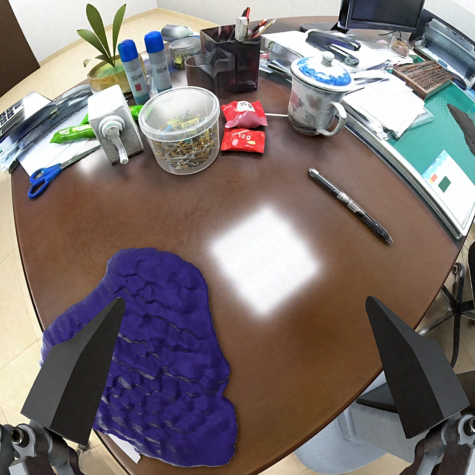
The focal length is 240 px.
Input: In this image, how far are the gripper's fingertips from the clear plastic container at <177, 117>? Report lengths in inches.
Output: roughly 8.7 inches
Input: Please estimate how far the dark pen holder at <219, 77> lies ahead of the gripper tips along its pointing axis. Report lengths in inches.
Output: Roughly 13.4 inches ahead of the tips.
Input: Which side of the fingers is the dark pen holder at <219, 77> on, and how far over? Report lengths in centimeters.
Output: 3.2 centimeters left, roughly.
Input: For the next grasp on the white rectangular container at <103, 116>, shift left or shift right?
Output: Left, no doubt.
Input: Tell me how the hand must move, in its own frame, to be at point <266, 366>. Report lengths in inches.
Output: It's 1.0 inches right, 6.2 inches down and 1.8 inches forward.
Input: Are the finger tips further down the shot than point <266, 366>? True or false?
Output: False.
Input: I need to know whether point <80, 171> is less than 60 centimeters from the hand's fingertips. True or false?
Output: True.
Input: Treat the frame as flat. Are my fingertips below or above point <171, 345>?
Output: In the frame, the fingertips are above point <171, 345>.
